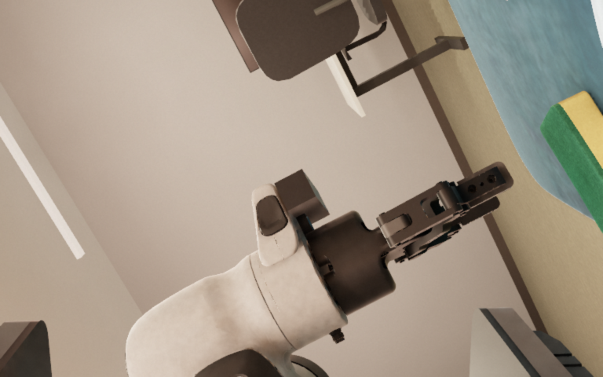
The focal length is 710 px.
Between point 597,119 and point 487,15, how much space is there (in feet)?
0.666

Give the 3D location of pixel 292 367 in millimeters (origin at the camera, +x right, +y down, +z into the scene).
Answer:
(-7, 149, 590)

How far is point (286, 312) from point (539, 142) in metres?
0.358

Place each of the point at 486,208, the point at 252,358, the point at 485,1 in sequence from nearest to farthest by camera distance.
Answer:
1. the point at 252,358
2. the point at 486,208
3. the point at 485,1

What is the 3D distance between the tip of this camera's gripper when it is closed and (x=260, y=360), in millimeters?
404

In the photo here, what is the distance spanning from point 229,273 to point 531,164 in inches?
16.30

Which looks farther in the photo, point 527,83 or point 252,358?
point 527,83

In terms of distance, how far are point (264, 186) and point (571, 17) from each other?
10.41 inches

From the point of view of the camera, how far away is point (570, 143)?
0.560m

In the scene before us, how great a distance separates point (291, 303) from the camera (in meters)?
0.547

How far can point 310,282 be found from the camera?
1.791ft

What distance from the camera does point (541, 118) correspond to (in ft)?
2.300

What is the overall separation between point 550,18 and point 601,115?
0.279 ft

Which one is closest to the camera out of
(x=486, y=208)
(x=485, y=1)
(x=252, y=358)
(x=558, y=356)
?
(x=558, y=356)

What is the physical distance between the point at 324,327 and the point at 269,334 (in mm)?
44

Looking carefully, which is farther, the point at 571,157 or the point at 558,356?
the point at 571,157

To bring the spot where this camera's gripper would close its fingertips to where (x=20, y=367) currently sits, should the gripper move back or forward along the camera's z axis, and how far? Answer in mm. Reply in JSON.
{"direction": "back", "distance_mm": 25}

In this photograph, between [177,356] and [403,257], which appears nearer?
[177,356]

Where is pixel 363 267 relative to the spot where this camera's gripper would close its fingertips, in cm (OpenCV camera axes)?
(5.6, 2.8, 40.0)

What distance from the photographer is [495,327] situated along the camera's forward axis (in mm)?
131

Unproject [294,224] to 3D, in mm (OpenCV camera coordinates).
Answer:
(-6, 30, 597)

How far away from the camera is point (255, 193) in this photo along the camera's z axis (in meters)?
0.579

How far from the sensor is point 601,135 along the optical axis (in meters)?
0.542

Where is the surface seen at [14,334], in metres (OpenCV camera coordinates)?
(-0.053, 0.027, 0.130)

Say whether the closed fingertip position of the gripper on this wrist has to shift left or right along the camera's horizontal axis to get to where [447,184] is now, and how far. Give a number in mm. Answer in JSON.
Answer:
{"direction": "right", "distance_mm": 113}

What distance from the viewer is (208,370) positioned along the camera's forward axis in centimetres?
54.5

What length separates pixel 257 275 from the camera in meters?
0.558
